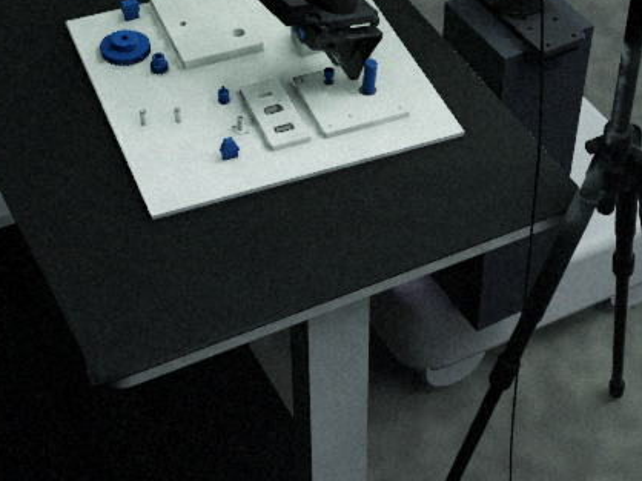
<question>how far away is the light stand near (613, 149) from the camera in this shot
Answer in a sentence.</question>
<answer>Its depth is about 1.50 m.</answer>
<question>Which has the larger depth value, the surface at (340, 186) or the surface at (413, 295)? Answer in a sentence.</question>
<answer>The surface at (413, 295) is more distant.</answer>
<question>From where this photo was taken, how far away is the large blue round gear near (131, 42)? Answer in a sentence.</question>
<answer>The camera is 1.76 m from the large blue round gear near (131, 42).</answer>
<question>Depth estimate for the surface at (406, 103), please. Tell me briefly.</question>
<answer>Around 1.71 m.</answer>
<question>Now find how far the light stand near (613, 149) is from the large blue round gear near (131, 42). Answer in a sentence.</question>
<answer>The distance is about 0.62 m.</answer>
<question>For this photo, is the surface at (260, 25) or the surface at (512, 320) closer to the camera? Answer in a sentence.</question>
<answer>That's the surface at (260, 25).</answer>
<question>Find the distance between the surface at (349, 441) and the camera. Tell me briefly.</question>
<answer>1.79 m.</answer>
